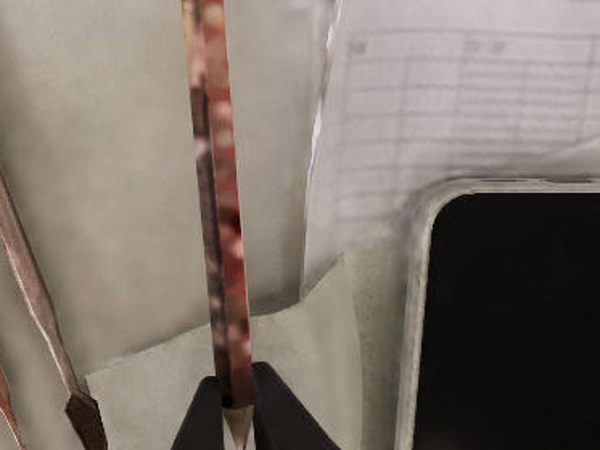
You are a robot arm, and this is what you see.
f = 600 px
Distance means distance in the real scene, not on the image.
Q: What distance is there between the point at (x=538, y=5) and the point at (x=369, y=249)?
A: 70mm
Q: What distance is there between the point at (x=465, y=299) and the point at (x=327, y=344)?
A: 36mm
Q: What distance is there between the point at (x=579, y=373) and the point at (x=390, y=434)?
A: 51mm
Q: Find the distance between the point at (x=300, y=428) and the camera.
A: 80mm
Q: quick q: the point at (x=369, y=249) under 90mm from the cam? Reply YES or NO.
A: NO
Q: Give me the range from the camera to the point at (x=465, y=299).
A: 155mm
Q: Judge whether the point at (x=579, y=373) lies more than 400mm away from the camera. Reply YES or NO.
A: NO
